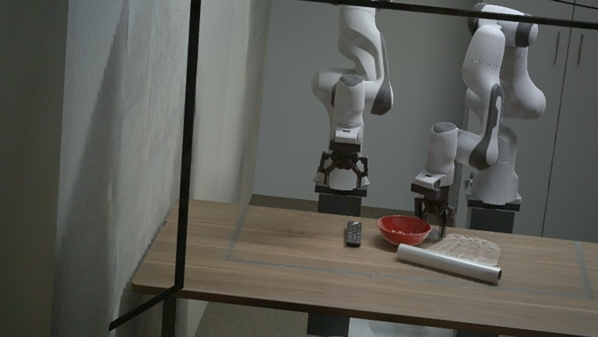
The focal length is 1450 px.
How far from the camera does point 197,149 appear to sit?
5.040 meters

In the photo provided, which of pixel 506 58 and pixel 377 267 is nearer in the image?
pixel 377 267

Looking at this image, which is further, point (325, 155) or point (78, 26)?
point (325, 155)

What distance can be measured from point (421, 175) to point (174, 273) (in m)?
0.831

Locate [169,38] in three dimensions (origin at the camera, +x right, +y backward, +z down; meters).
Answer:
(-0.370, -4.149, -0.370)

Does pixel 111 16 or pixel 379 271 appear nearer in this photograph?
pixel 111 16

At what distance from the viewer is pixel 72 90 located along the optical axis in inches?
118.96

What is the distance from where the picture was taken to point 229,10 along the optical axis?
5419 mm

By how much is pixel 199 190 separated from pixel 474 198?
1.056m

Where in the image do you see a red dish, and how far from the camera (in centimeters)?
[399, 234], 427.8 centimeters

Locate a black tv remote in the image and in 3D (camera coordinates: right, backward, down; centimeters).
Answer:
[355, 234], at (16.9, -434.7, 19.7)

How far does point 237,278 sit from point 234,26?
186.1cm

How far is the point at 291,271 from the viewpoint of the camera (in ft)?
13.379

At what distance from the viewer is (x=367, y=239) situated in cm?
437.5

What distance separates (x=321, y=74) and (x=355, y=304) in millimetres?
1016

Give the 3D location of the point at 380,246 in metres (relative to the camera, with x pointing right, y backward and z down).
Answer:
(0.242, -4.327, 0.231)

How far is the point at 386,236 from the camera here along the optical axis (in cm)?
431.5

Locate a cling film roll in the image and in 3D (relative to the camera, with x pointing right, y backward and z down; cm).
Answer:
(408,255), at (31.6, -420.5, 25.1)

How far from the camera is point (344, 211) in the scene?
475.9cm

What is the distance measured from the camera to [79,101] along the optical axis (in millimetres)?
3093
